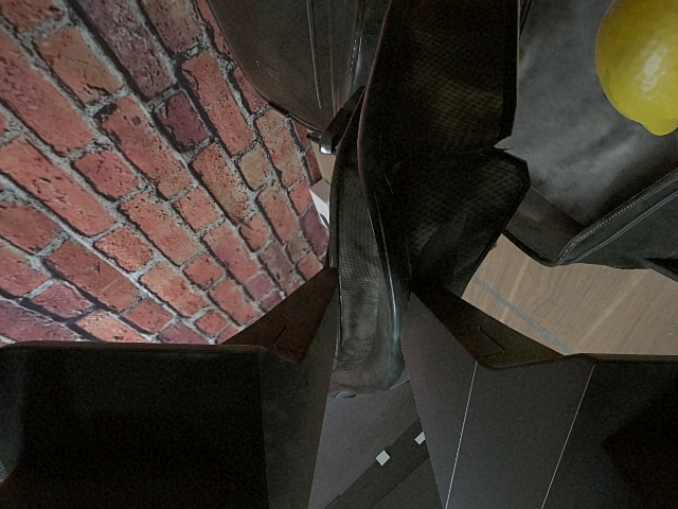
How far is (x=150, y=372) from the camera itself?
38 mm

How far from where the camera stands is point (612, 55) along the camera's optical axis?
0.595 feet

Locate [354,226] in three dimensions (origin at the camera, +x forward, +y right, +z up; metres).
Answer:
(0.123, 0.005, 0.009)

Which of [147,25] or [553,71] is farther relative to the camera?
[147,25]

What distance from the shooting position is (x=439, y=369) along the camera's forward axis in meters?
0.077

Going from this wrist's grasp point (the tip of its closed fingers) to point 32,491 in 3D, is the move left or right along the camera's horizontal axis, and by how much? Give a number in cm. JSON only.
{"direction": "left", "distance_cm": 3.9}

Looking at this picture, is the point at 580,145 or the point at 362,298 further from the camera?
the point at 580,145

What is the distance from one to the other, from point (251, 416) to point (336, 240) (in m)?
0.086

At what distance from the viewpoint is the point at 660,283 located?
37.5 cm

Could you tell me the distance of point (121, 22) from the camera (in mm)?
518

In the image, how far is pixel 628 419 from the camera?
0.040 metres

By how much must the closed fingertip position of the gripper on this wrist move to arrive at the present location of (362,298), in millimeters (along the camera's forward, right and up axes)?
(24, 0, -6)

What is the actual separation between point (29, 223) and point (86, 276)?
0.129 meters

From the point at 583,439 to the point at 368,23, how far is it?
18.2 cm

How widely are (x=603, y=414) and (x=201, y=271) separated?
85.9 cm

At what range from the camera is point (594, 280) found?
443 mm

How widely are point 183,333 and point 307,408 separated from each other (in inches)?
36.35

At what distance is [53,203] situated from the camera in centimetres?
59.4

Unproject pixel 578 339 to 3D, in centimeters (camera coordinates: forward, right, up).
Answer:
(54.3, 32.8, -11.7)

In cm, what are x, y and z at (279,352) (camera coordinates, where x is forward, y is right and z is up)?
(6.1, -0.9, -1.5)

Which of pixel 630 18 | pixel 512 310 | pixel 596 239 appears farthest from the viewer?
pixel 512 310

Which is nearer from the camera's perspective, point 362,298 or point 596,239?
point 362,298

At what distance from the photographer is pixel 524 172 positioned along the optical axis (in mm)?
73

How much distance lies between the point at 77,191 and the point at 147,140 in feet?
0.425

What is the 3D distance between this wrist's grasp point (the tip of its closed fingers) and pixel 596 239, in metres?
0.210

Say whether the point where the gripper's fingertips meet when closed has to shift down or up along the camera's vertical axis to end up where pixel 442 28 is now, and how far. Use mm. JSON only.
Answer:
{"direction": "up", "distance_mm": 51}

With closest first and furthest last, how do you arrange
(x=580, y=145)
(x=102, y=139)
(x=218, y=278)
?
(x=580, y=145) → (x=102, y=139) → (x=218, y=278)
